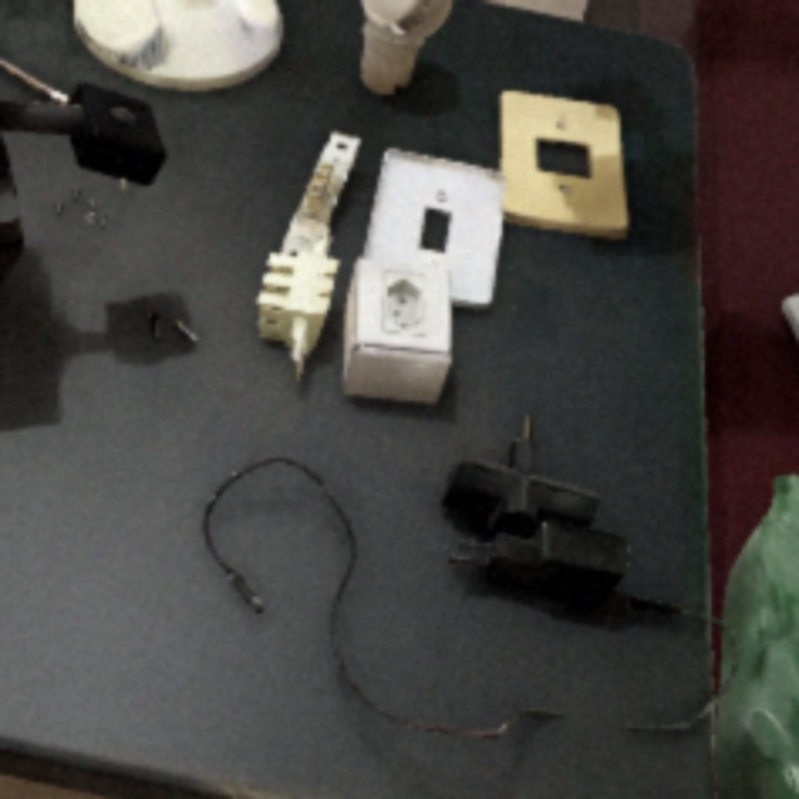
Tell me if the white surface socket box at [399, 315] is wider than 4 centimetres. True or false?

true

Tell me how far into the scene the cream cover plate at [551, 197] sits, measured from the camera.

72 centimetres from the camera.

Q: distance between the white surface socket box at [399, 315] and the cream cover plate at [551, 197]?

My estimate is 17 centimetres.

